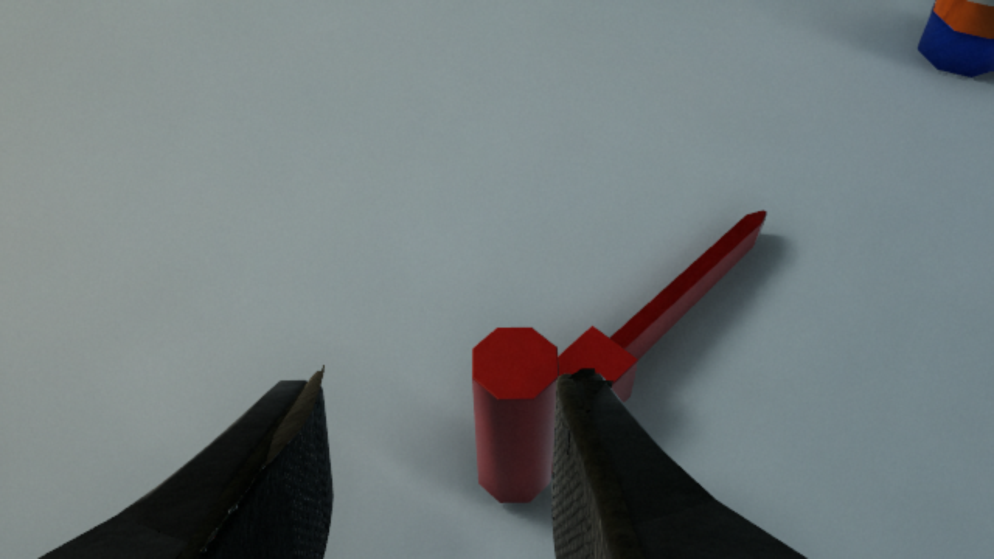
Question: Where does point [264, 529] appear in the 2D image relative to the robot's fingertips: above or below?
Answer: Point [264, 529] appears below the robot's fingertips in the 2D image.

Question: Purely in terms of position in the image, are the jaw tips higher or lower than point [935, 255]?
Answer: The jaw tips are lower in the image.

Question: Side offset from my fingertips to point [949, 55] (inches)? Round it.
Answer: Close to 5 inches to the right.

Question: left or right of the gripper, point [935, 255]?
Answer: Right for point [935, 255].

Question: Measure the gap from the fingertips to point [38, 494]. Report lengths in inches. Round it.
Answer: 4 inches from the fingertips.

